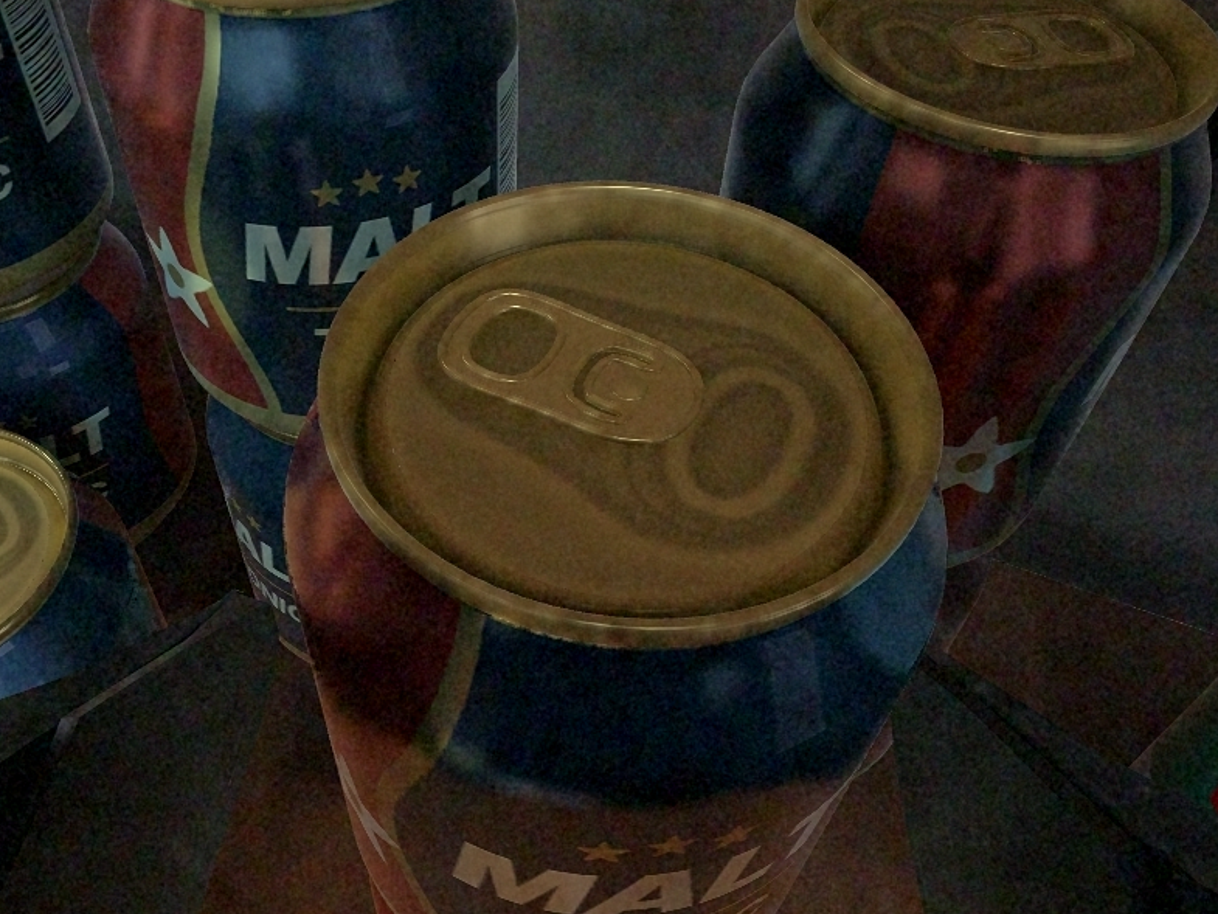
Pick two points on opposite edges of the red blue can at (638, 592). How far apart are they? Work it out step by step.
Physical span ≈ 5.6 cm
Opposite edges: (296, 605), (944, 582)
Span in pixels = √((944 − 296)² + (605 − 582)²) = 648 px
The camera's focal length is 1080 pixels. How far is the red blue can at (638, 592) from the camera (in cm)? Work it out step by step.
Distance = focal length × physical span / span in pixels = 1080 × 5.6 / 648 = 9.3 cm
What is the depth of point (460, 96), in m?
0.155
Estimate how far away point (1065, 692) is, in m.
0.276
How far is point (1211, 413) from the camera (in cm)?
28.2
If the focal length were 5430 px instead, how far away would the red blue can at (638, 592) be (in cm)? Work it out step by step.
Distance = focal length × physical span / span in pixels = 5430 × 5.6 / 648 = 46.9 cm
